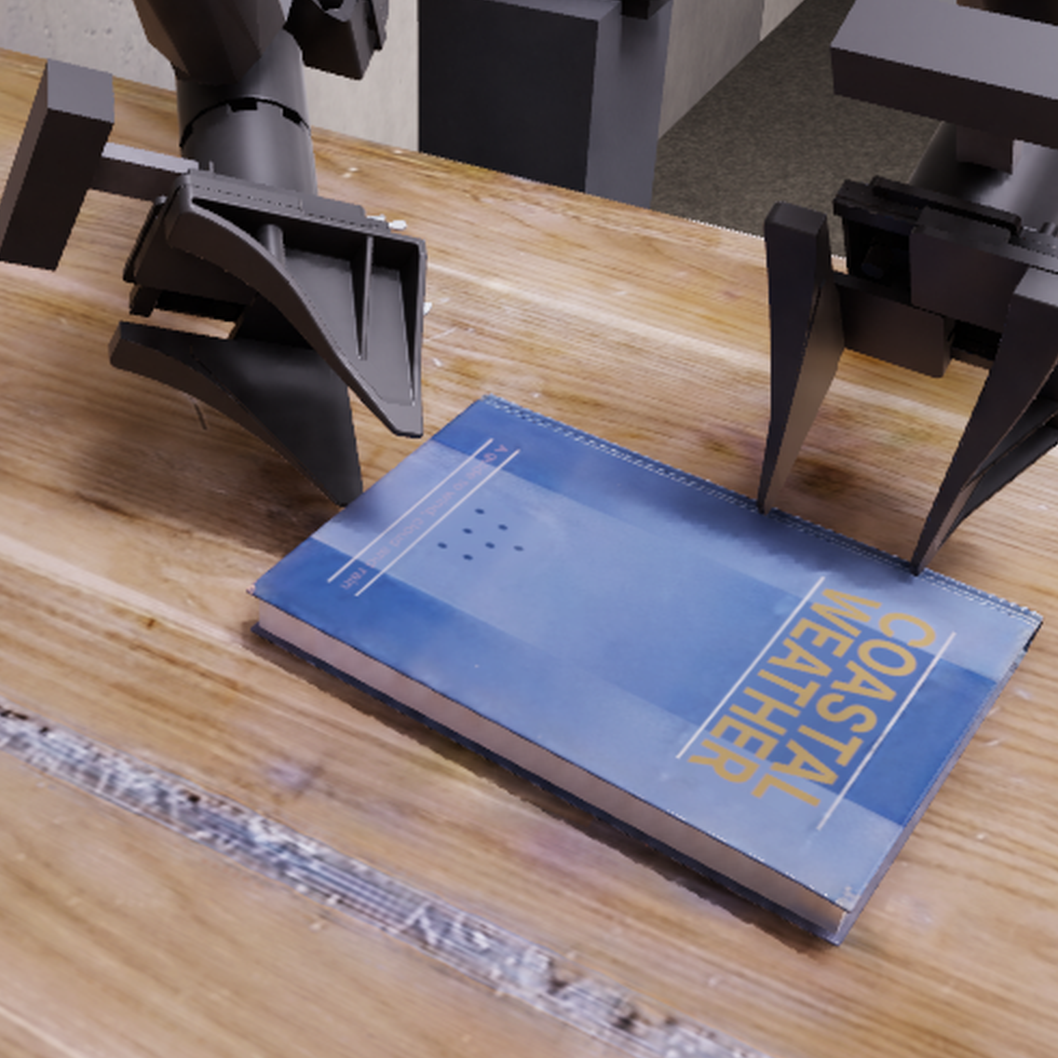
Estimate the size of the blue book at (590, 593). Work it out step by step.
Physical span: about 24.4 cm
Opposite edges: (378, 479), (943, 783)
Span in pixels = sqrt((943 - 378)^2 + (783 - 479)^2) = 642 px
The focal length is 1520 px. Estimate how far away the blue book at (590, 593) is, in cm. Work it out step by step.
Depth = focal length * physical span / span in pixels = 1520 * 24.4 / 642 = 57.8 cm
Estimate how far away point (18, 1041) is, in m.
0.467
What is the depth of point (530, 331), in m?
0.747
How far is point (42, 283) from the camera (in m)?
0.799
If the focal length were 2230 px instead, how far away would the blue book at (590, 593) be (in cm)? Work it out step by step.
Depth = focal length * physical span / span in pixels = 2230 * 24.4 / 642 = 84.8 cm
